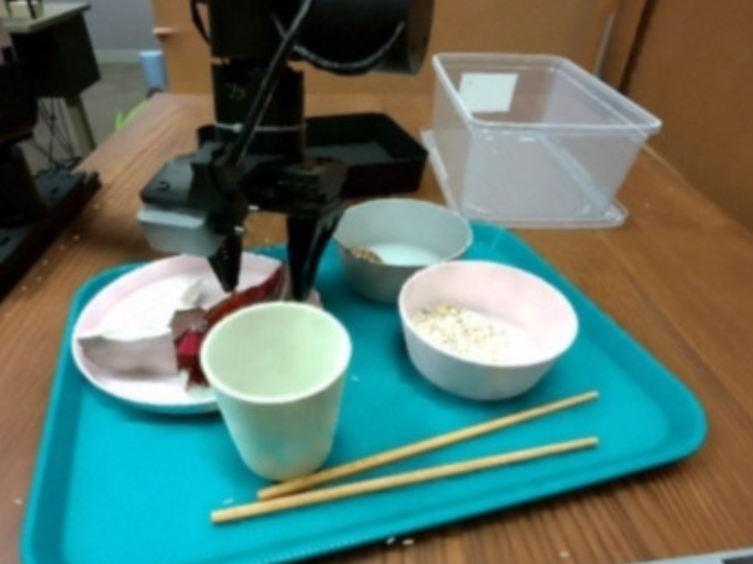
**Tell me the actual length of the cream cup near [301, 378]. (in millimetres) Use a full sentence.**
The real-world length of the cream cup near [301, 378] comes to approximately 98 millimeters.

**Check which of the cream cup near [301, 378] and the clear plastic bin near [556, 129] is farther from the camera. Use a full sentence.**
Depth comparison of the cream cup near [301, 378] and the clear plastic bin near [556, 129]: the farther is the clear plastic bin.

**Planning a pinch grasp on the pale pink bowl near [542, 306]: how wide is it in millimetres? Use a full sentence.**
The real width of the pale pink bowl near [542, 306] is roughly 115 millimeters.

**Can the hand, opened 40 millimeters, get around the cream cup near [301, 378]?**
No.

